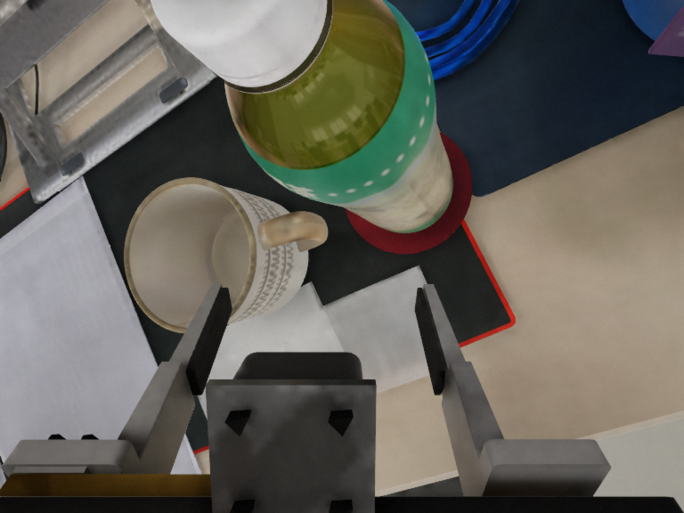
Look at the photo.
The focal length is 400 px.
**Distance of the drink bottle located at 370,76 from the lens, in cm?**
9.1

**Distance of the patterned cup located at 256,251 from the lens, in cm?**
21.2

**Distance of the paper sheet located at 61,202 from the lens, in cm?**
36.1

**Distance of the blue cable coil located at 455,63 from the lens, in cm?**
25.3

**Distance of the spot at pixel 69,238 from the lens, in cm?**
35.6

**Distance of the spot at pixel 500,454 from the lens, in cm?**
9.2

